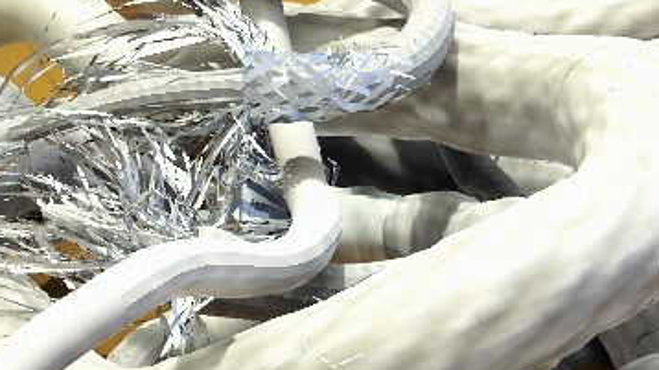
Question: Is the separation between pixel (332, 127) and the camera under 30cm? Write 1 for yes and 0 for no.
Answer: 0

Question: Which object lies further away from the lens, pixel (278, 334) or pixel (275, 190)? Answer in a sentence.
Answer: It would be pixel (275, 190).

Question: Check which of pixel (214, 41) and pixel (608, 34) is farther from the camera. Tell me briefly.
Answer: pixel (608, 34)

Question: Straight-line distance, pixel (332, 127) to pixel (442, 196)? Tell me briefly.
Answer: About 2.3cm apart.

